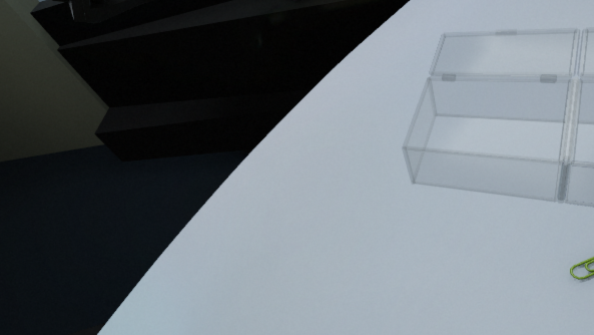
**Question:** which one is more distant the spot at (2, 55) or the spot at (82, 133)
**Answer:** The spot at (82, 133).

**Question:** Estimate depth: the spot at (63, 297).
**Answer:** ~1.39 meters.

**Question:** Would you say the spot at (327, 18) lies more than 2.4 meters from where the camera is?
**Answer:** No.

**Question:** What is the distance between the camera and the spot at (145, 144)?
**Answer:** ~1.62 meters.

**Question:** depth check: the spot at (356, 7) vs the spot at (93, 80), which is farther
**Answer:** The spot at (93, 80).

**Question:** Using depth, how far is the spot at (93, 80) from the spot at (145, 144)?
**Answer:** ~0.29 meters.

